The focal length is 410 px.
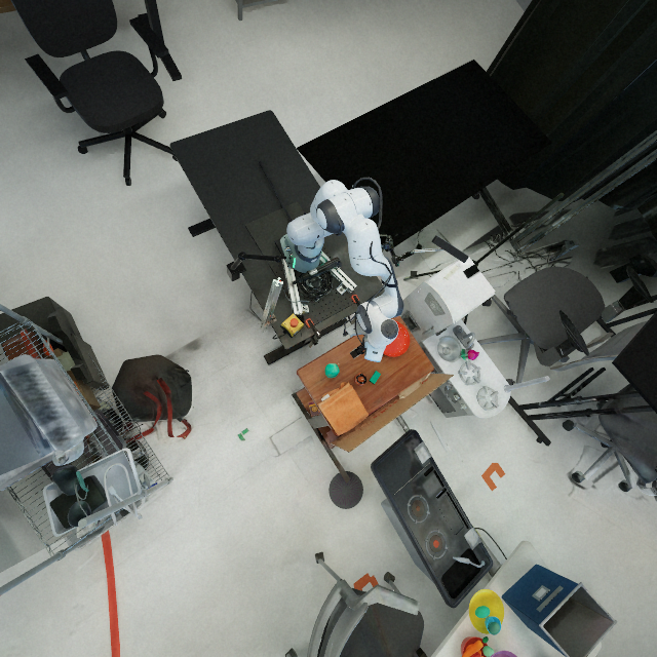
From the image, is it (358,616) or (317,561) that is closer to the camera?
(358,616)

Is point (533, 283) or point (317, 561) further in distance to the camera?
point (533, 283)

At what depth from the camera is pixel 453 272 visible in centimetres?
209.5

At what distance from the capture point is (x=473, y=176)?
7.983 feet

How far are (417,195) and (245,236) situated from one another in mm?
998

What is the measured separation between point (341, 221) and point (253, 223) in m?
0.859

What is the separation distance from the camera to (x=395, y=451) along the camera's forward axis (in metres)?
2.290

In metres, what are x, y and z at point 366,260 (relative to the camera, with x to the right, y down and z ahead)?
(0.126, -0.223, 1.340)

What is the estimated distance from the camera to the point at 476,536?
2.249 m

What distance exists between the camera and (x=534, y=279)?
2624 millimetres

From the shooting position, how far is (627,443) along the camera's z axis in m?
2.424

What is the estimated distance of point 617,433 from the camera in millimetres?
2432

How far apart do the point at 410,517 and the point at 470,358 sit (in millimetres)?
942

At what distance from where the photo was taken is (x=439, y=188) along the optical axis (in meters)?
2.359

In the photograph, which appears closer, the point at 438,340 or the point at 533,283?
the point at 438,340

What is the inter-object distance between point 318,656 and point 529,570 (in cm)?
108.6

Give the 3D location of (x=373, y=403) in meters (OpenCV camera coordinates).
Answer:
(0.208, 0.351, 1.913)
